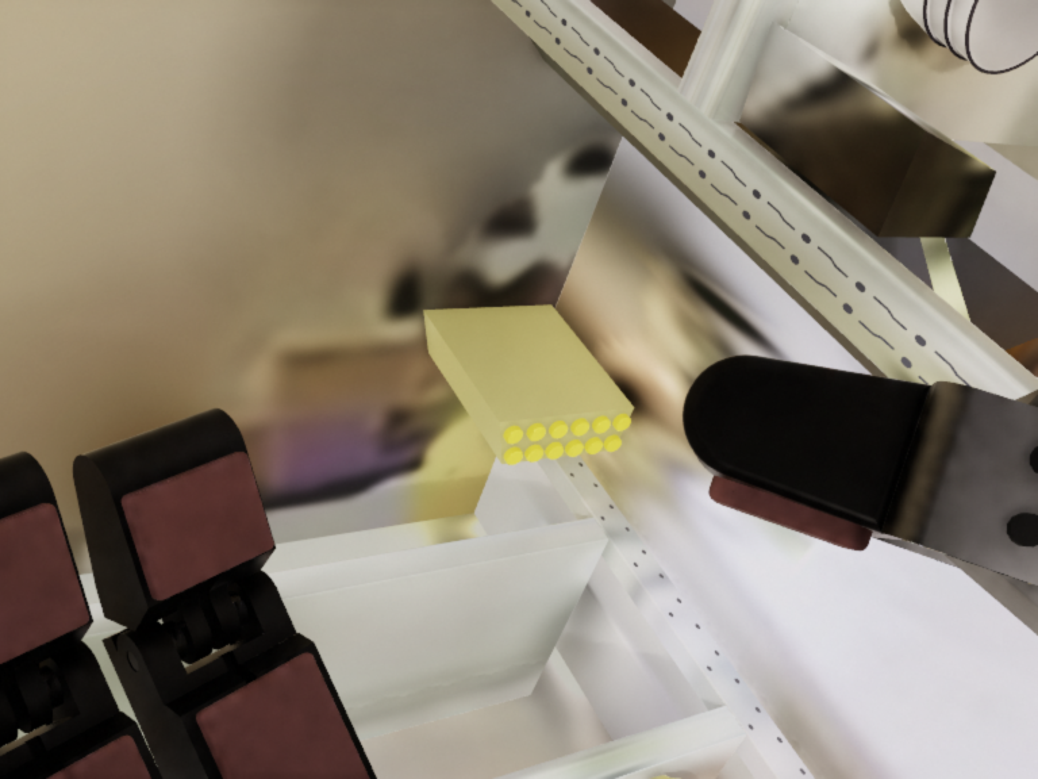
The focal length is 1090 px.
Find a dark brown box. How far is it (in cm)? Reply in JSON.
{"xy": [923, 180], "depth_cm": 73.9}
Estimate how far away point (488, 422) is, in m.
1.716
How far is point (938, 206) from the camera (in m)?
0.767
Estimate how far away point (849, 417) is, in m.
0.133
